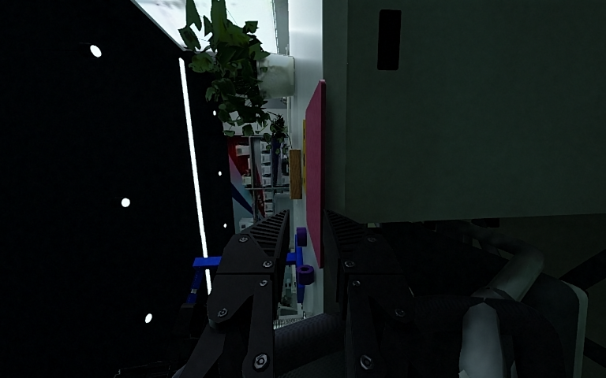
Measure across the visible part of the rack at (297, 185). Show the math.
Physical span ~ 12.8 cm
Edges: (294, 149), (296, 199)
Span in pixels = sqrt((296 - 294)**2 + (199 - 149)**2) = 50 px
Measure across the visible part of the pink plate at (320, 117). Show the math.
Physical span ~ 16.9 cm
Edges: (315, 88), (315, 257)
Span in pixels = 257 - 88 = 169 px
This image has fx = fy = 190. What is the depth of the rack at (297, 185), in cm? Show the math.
Depth = focal length * physical span / span in pixels = 190 * 12.8 / 50 = 48.6 cm
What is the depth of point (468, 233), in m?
0.405
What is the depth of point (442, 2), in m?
0.195
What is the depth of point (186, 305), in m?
0.312
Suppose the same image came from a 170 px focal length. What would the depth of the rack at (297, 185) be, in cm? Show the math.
Depth = focal length * physical span / span in pixels = 170 * 12.8 / 50 = 43.5 cm
